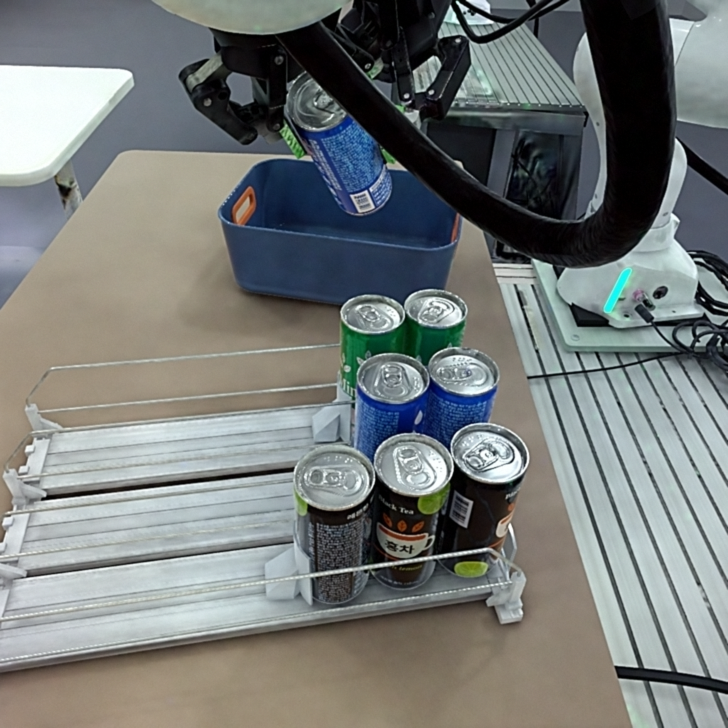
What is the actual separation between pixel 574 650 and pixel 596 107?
0.676 m

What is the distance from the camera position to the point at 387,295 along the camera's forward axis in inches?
28.43

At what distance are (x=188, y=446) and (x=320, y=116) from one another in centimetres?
30.8

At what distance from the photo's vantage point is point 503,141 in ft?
6.155

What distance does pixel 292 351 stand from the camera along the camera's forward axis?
0.689m

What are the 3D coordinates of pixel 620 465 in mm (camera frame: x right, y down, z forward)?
(315, 124, 762)

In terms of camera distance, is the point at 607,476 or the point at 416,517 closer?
the point at 416,517

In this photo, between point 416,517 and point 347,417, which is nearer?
point 416,517

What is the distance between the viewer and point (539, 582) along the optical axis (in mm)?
485

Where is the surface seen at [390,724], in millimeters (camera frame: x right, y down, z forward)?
(17, 235, 404)

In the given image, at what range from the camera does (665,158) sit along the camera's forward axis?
0.192m

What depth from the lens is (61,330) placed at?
2.312ft

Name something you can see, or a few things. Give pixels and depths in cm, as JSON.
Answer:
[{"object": "black cable", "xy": [708, 686], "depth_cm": 51.6}, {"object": "black beverage can", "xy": [328, 529], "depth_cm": 38.8}, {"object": "white can dispenser", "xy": [146, 615], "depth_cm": 44.3}]

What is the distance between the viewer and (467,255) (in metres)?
0.860

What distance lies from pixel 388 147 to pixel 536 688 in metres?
0.365

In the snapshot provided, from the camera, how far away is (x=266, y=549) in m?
0.487

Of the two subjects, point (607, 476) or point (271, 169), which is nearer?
point (607, 476)

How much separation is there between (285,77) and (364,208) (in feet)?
0.555
